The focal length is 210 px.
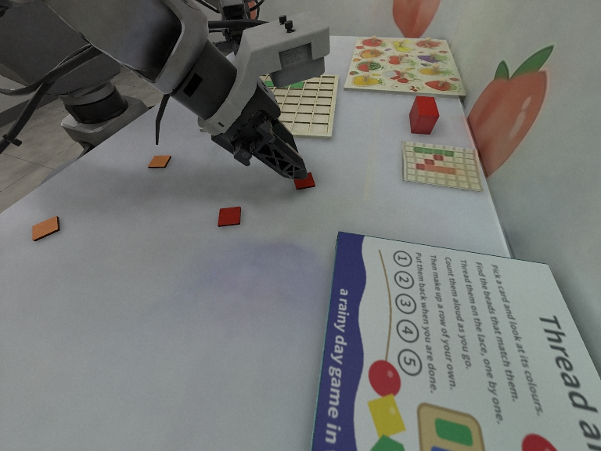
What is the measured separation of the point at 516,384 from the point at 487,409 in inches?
0.96

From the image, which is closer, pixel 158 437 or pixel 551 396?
pixel 551 396

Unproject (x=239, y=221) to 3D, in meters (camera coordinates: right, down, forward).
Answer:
(-0.069, -0.005, 0.236)

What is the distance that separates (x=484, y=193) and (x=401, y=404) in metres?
0.25

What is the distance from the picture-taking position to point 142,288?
20.0 centimetres

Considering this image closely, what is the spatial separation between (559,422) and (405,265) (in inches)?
4.21

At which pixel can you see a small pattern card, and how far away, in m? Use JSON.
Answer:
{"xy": [418, 169], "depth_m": 0.273}

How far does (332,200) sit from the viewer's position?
0.826 feet

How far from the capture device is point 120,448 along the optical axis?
0.14 m

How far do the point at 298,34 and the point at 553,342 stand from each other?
0.26 meters

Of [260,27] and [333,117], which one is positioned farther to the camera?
[333,117]

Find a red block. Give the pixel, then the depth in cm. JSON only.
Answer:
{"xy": [422, 110], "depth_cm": 30.3}

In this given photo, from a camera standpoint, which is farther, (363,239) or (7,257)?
(7,257)

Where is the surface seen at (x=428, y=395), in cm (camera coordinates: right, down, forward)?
(7.4, 9.8, 12.1)

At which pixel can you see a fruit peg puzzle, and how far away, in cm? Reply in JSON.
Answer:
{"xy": [443, 50], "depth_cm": 48.3}

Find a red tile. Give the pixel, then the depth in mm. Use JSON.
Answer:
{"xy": [232, 216], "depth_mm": 240}

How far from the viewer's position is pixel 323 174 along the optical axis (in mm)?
277

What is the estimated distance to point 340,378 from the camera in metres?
0.13

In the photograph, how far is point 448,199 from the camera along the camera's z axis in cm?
24.6

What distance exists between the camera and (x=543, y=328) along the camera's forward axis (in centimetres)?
13.7

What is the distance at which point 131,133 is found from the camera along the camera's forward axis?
0.35m
